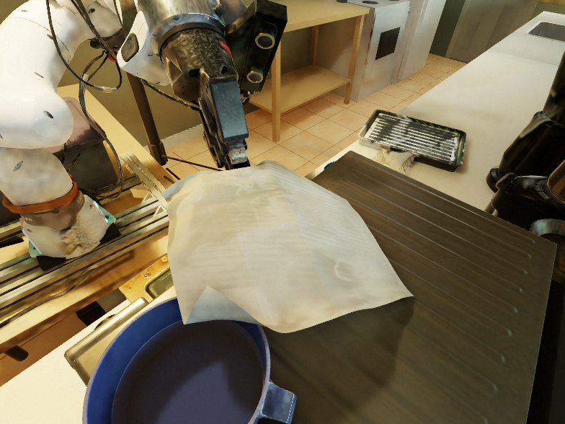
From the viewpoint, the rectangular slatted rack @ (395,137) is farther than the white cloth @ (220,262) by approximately 705 mm.
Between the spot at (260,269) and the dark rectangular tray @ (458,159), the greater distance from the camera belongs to the dark rectangular tray @ (458,159).
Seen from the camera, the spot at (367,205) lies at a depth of 373 mm.
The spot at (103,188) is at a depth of 950 mm.
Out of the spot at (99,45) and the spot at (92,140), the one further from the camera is the spot at (92,140).
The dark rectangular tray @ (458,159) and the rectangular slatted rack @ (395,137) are 207 mm apart.
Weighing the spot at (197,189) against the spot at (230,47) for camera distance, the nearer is the spot at (197,189).
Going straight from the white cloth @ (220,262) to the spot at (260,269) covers 31 mm.
